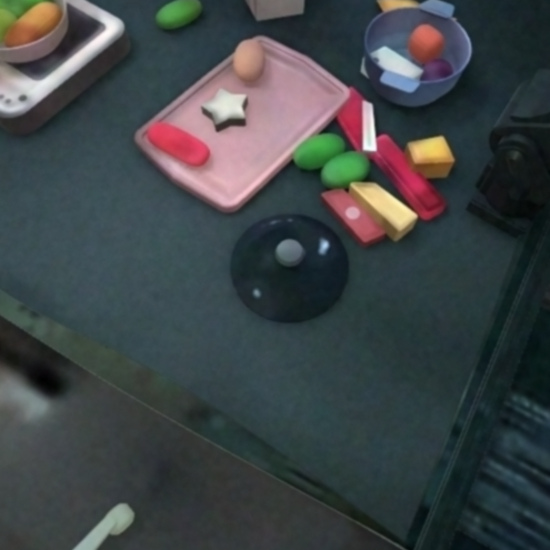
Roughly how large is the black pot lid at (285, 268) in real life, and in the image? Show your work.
Physical size ≈ 11.9 cm
Edge pixels: (230, 268), (348, 268)
Size in pixels = 348 − 230 = 118 px
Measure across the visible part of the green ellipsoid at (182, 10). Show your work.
Physical size ≈ 6.1 cm
Edge pixels: (157, 23), (199, 2)
Size in pixels = √((199 − 157)² + (23 − 2)²) = 47 px
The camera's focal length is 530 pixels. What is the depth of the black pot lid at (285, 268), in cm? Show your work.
Distance = focal length × physical size ÷ size in pixels = 530 × 11.9 ÷ 118 = 53.4 cm
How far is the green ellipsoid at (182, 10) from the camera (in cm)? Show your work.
Distance = focal length × physical size ÷ size in pixels = 530 × 6.1 ÷ 47 = 68.8 cm
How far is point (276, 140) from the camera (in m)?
0.602
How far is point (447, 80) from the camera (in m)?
0.593
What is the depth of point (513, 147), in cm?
45.4
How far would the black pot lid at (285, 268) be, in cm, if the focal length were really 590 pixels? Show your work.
Distance = focal length × physical size ÷ size in pixels = 590 × 11.9 ÷ 118 = 59.5 cm
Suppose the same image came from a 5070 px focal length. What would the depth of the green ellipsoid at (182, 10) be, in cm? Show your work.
Distance = focal length × physical size ÷ size in pixels = 5070 × 6.1 ÷ 47 = 658.0 cm
